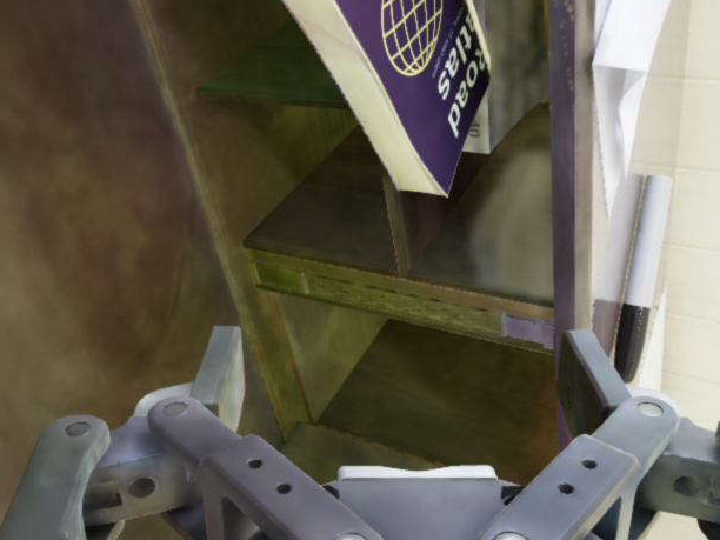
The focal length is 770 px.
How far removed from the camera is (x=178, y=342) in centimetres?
51.6

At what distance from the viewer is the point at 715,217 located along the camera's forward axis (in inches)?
26.58

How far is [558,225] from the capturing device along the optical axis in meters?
0.403

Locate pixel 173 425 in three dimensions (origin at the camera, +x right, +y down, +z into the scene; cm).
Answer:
(-3.8, 3.2, 15.7)

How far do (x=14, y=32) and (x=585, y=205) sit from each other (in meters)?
0.292

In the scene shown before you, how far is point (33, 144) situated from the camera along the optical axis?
15.42 inches

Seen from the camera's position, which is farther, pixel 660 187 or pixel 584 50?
pixel 660 187

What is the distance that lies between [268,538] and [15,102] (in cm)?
31.8

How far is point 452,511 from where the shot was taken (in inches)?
5.44

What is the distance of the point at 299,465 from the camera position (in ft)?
2.085

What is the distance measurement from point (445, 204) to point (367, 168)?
0.100 m

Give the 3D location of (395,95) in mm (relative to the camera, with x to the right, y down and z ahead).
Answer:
(18, -85, 375)

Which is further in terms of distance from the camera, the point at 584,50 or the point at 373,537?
the point at 584,50

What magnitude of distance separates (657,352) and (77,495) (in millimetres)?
674

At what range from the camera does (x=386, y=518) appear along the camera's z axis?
0.448ft

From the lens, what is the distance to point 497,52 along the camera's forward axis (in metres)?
0.501

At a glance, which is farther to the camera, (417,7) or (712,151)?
(712,151)
